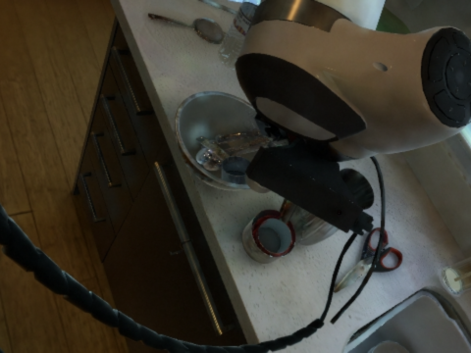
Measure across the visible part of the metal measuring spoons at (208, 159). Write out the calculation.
Real span ≈ 4.6 cm
Edge pixels: (198, 152), (219, 168)
Span in pixels = √((219 - 198)² + (168 - 152)²) = 26 px
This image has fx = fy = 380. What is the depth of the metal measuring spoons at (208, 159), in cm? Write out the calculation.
Depth = focal length · real span / span in pixels = 380 · 4.6 / 26 = 67.2 cm
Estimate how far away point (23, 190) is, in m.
1.37
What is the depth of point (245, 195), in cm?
69.5
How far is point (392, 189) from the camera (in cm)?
93.2
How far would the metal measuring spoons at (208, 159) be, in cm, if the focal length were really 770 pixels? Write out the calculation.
Depth = focal length · real span / span in pixels = 770 · 4.6 / 26 = 136.2 cm
